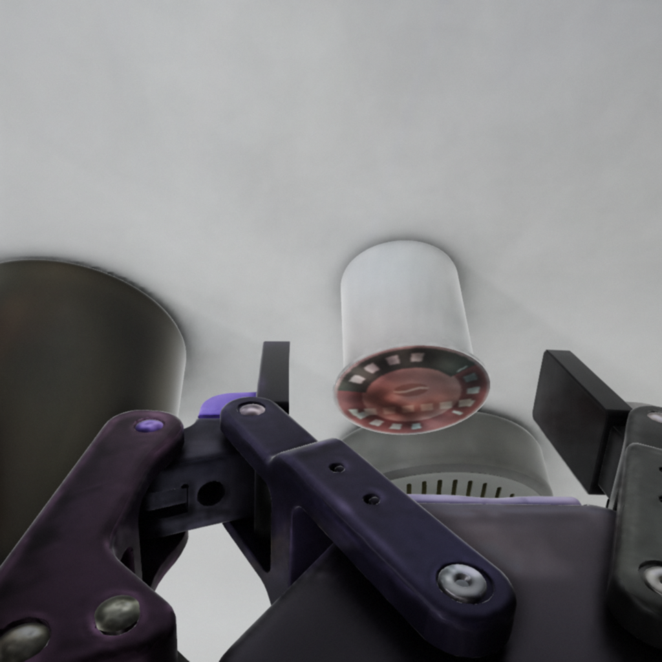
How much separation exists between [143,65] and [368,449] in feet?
0.573

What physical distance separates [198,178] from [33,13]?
5.5 centimetres

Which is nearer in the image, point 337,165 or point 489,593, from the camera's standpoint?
point 489,593

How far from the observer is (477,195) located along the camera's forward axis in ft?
0.593

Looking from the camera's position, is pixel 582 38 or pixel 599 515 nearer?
pixel 599 515

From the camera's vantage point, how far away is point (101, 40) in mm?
145

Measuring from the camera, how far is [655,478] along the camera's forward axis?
9.5 centimetres

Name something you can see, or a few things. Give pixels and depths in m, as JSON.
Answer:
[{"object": "small coffee pod", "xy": [401, 339], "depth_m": 0.166}]

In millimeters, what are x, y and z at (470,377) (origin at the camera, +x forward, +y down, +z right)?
(172, 13, 40)

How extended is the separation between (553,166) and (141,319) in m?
0.136

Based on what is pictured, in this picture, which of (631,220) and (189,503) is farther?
(631,220)

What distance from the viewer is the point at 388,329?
0.560ft

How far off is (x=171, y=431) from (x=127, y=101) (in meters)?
0.094

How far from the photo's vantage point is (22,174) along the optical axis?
174 mm

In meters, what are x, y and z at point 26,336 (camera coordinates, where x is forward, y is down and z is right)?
(0.175, 0.002, -0.087)

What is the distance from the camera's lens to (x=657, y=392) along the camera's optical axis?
0.261 meters

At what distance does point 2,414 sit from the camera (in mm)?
157

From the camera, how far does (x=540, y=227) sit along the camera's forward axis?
0.624 ft
